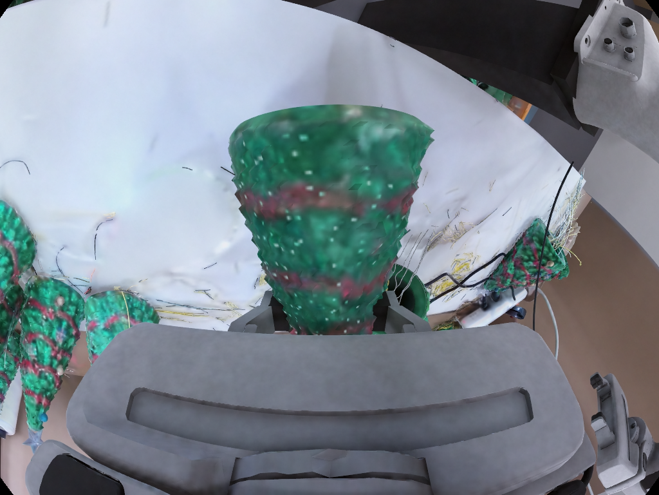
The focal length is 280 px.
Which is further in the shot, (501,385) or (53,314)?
(53,314)

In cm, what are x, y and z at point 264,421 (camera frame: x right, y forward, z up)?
(-2.1, 7.4, -5.5)

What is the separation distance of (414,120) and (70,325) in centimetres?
38.1

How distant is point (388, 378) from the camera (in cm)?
8.7

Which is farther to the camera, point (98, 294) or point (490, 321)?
point (490, 321)

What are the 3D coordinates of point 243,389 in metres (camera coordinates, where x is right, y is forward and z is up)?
(-0.029, 0.082, -0.048)

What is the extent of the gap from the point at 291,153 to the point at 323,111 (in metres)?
0.019

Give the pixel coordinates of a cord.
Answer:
[473,272]

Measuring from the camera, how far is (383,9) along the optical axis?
56.5cm

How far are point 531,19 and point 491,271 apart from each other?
45.1 centimetres

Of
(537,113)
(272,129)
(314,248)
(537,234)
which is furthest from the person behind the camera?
(537,113)

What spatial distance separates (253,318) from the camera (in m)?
0.130

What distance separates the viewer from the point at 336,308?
0.412 feet

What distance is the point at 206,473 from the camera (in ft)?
0.162

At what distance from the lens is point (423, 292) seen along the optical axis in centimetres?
32.1

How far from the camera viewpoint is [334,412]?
0.076 metres

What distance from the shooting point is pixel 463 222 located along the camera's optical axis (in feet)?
1.120

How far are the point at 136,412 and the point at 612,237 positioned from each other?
104.0 cm
